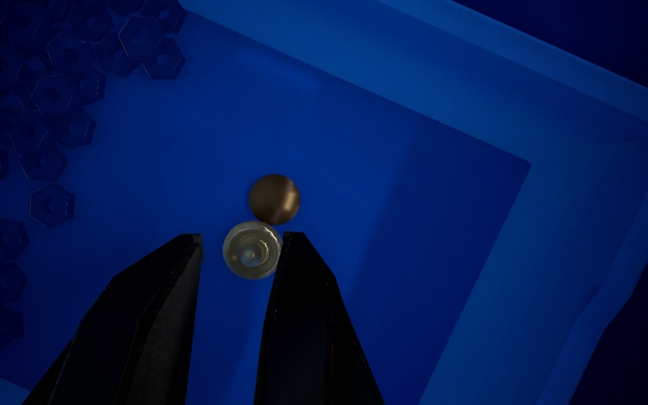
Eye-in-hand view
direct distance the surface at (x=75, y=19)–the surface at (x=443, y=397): 0.098 metres
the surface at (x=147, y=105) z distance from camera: 0.125 metres
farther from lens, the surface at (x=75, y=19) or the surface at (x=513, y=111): The surface at (x=75, y=19)
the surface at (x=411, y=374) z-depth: 0.125 metres
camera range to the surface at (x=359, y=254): 0.125 metres
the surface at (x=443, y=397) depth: 0.114 metres
